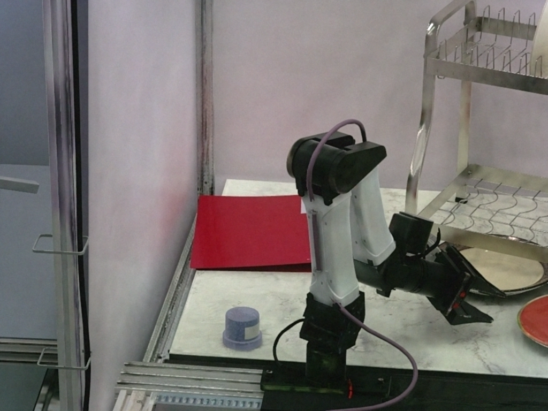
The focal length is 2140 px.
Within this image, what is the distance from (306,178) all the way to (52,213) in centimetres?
40.9

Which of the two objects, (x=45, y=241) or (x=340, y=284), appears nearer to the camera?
(x=340, y=284)

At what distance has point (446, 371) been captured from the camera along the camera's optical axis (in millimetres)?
3385

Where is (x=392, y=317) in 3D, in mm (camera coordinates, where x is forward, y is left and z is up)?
(3551, -197, -186)

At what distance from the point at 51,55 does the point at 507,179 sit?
130.7cm

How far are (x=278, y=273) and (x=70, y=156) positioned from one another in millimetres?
852

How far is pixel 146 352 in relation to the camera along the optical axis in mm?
3494

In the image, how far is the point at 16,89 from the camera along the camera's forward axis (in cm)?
407.0

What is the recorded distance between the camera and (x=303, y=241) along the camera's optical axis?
377.6 cm

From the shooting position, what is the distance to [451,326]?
3.526 meters

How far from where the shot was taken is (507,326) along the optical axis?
3526 mm

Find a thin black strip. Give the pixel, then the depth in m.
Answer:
(78, 182), 2.927 m

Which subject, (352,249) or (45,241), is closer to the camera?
(352,249)

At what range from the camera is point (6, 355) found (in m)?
3.407

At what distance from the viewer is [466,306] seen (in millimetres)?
3462

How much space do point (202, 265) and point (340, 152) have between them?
0.648m

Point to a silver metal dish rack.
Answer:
[476, 72]

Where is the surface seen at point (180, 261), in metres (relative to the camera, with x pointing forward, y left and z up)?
(3.813, 0.167, -0.101)

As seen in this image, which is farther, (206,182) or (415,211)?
(206,182)

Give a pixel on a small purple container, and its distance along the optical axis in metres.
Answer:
[242, 324], 3.422 metres
